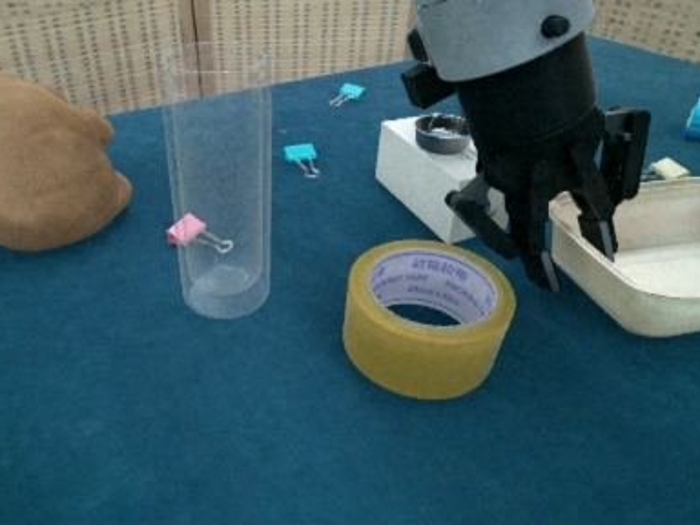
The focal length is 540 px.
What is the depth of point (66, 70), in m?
1.099
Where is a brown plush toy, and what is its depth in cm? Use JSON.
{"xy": [62, 194], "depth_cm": 42.4}
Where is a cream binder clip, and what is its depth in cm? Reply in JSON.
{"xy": [668, 168], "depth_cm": 54.0}
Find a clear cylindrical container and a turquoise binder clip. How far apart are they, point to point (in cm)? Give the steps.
Clear cylindrical container: pixel (225, 159), depth ≈ 30.9 cm
Turquoise binder clip: pixel (298, 154), depth ≈ 57.9 cm
Gap across the image ≈ 7.9 cm
Depth gap = 57.9 - 30.9 = 27.0 cm
Total distance = sqrt(gap across the image^2 + depth gap^2) = sqrt(7.9^2 + 27.0^2) = 28.1 cm
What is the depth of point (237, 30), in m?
1.125
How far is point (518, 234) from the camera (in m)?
0.380
